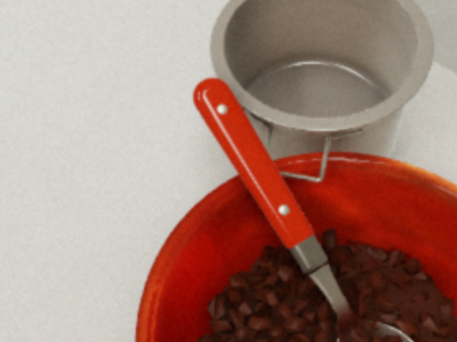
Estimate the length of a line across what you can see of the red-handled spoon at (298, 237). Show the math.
True size ≈ 13.2 cm
Opposite edges: (193, 91), (371, 338)
Size in pixels = √((371 − 193)² + (338 − 91)²) = 304 px
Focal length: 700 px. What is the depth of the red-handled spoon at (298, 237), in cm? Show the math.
Distance from the camera = focal length × true size / size in pixels = 700 × 13.2 / 304 = 30.4 cm
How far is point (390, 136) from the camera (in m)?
0.337
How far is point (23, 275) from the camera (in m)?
0.361
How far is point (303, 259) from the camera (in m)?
0.296
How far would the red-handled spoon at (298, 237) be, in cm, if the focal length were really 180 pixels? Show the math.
Distance from the camera = focal length × true size / size in pixels = 180 × 13.2 / 304 = 7.8 cm
